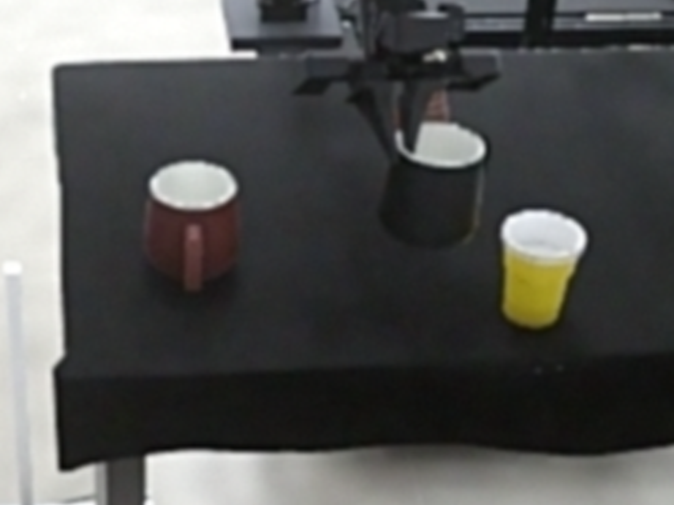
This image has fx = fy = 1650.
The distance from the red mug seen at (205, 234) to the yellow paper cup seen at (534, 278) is 0.30 m.
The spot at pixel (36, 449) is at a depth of 2.48 m.
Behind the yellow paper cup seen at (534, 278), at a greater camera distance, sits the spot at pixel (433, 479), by 0.98 m.
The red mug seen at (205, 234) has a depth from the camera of 1.54 m.
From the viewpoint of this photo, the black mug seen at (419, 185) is 1.51 m away.
